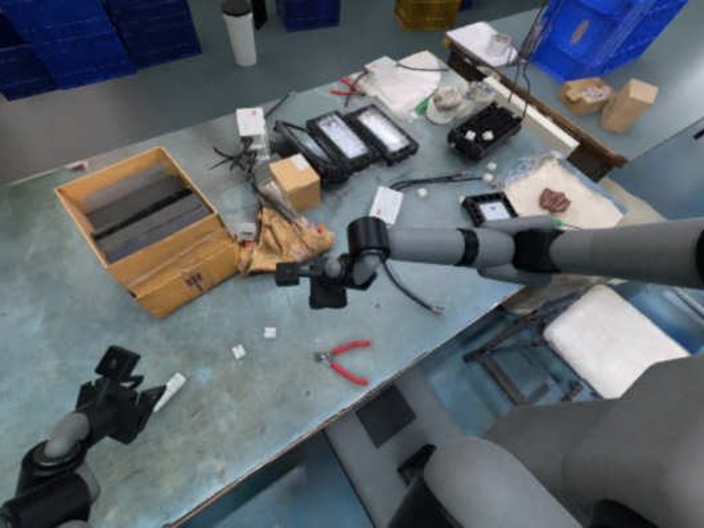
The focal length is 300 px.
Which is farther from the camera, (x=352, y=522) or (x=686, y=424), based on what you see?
(x=352, y=522)

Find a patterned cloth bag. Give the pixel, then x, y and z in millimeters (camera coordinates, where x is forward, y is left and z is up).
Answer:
[308,247], at (756, 113, 42)

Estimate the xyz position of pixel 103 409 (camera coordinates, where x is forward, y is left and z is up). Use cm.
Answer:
(41.9, 36.2, -21.2)

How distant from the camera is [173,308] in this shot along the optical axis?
2.228 feet

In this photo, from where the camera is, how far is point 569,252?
0.437 metres

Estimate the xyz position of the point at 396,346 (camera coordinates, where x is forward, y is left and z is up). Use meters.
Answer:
(0.707, -0.102, -0.193)

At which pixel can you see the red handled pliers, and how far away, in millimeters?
(333, 364), 660 millimeters

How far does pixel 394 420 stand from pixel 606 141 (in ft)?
4.361

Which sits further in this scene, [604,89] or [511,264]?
[604,89]

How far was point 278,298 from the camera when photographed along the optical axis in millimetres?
728

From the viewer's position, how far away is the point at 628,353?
3.307 ft

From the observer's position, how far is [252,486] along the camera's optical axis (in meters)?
1.210

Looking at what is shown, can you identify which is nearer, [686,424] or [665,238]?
[686,424]

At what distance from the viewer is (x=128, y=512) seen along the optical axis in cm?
51.2

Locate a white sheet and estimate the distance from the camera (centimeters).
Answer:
(419, 86), 120.6 centimeters

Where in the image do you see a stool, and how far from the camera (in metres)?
[616, 338], 1.028 metres

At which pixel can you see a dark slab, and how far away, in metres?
[182,198], 0.586 metres

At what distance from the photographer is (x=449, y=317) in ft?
2.482

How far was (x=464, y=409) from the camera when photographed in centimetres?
144.6

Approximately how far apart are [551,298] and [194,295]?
1721 millimetres

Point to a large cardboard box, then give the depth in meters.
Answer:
(198, 259), 0.621 meters

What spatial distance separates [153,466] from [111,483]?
0.072 m

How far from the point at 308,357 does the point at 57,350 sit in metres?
0.539
